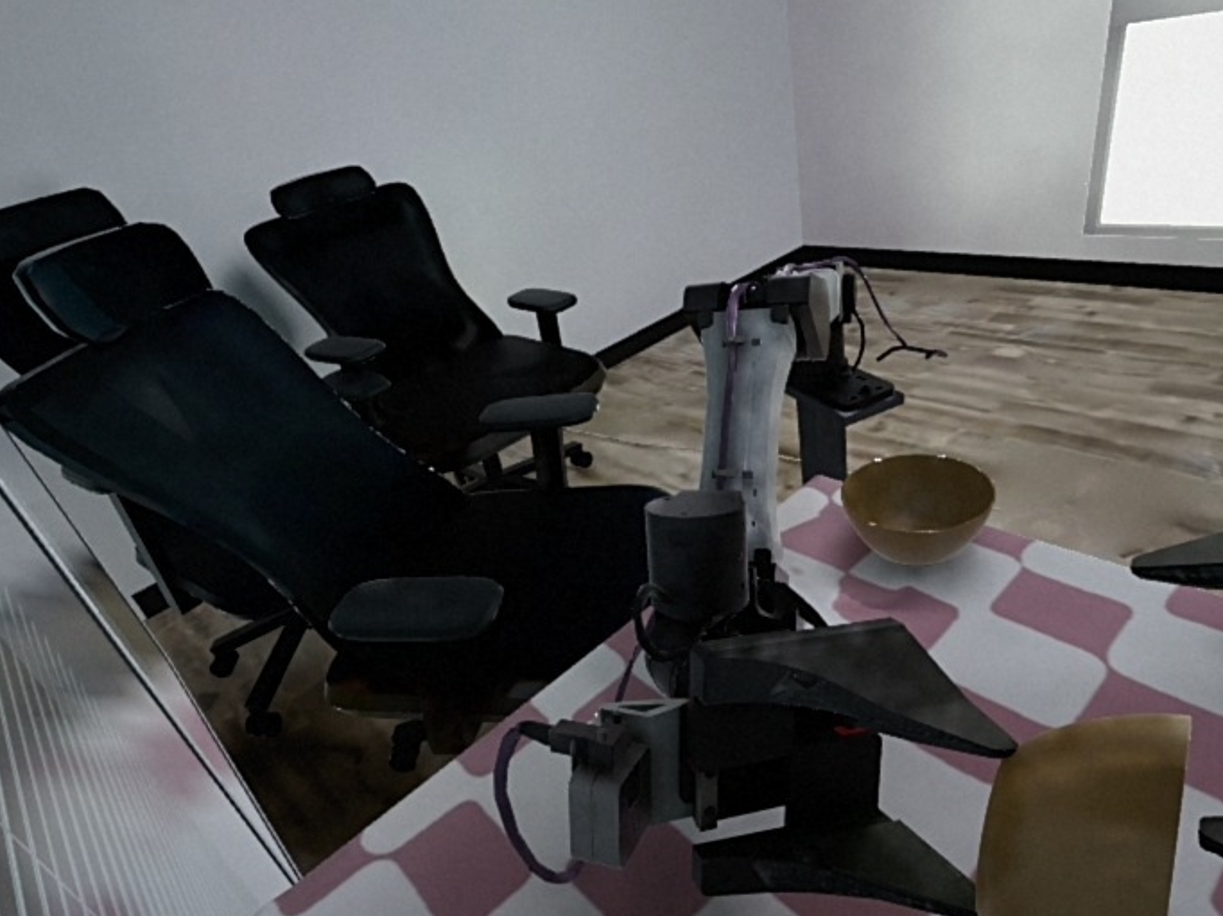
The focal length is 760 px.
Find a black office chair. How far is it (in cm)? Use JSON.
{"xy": [560, 570], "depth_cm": 125.2}
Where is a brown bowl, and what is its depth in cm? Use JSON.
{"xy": [1064, 796], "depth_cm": 25.0}
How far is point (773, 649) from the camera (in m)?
0.33
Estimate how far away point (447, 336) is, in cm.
208.8
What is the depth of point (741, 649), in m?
0.32
